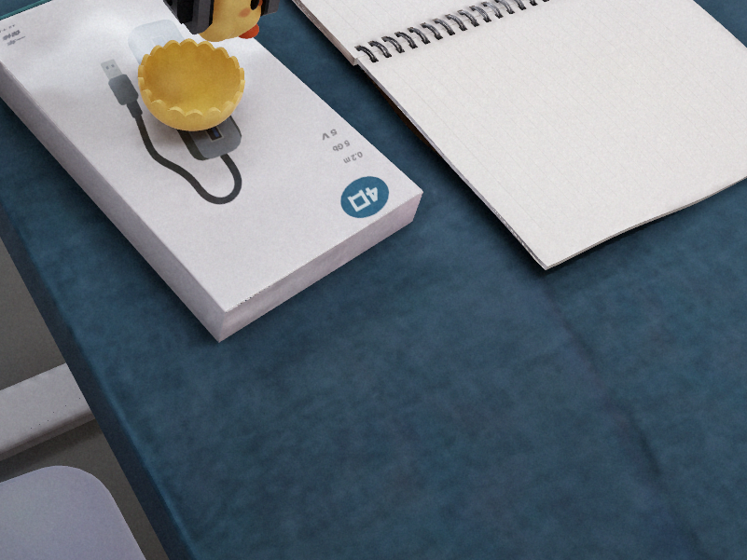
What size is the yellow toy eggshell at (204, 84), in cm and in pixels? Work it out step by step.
Real size ≈ 4.6 cm
Endpoints: (138, 84), (245, 84)
Apparent size = 245 - 138 = 107 px
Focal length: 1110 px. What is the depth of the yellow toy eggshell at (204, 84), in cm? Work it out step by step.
Depth = focal length · real size / apparent size = 1110 · 4.6 / 107 = 47.7 cm
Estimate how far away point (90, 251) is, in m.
0.46
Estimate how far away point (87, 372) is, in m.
0.43
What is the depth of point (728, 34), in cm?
60.6
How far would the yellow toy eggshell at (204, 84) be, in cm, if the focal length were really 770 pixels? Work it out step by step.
Depth = focal length · real size / apparent size = 770 · 4.6 / 107 = 33.1 cm
